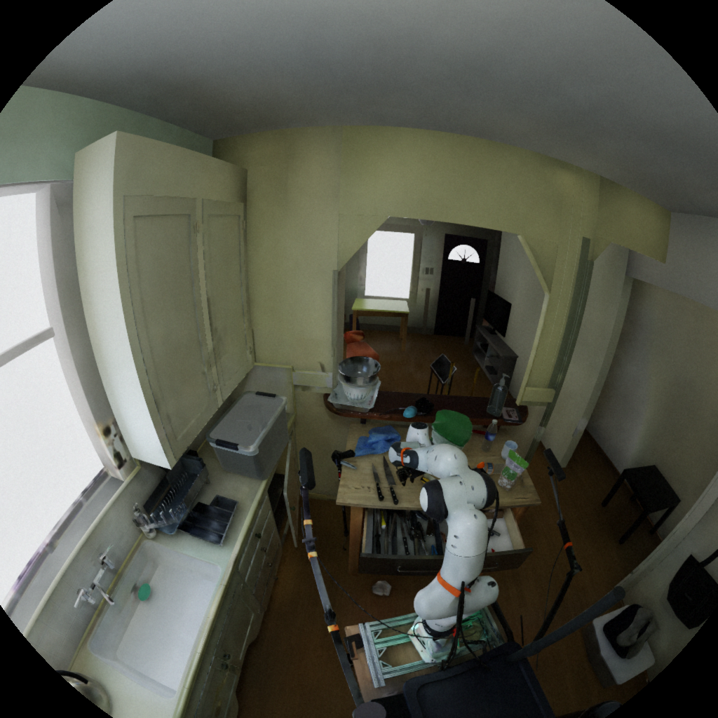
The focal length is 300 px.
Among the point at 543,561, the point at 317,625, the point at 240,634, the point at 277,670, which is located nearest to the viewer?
the point at 240,634

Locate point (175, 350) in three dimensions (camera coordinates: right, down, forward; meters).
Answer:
(-0.698, -0.033, 0.995)

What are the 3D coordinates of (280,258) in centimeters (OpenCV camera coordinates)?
(-43.0, -54.8, 153.4)

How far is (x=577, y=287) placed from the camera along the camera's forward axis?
1.432m

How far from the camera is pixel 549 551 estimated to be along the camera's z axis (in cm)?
169.8

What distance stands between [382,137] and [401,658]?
2252 millimetres

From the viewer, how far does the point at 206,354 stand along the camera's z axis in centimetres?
122.2

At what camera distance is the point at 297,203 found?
1.403 metres

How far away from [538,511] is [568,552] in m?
1.760

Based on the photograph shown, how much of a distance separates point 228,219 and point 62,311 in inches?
35.14

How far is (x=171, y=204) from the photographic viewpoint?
2.688 ft

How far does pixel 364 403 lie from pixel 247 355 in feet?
2.468

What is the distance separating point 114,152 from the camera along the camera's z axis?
0.491 m

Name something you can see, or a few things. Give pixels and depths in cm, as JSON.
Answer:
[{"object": "packet", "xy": [512, 468], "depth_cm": 129.4}, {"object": "grey box", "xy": [263, 428], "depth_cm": 135.1}, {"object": "wall cupboard door", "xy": [164, 235], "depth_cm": 83.1}]

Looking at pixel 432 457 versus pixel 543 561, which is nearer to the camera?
pixel 432 457

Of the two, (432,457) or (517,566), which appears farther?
(517,566)

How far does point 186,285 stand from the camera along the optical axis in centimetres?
102.4

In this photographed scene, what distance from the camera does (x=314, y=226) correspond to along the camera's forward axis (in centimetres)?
145.1
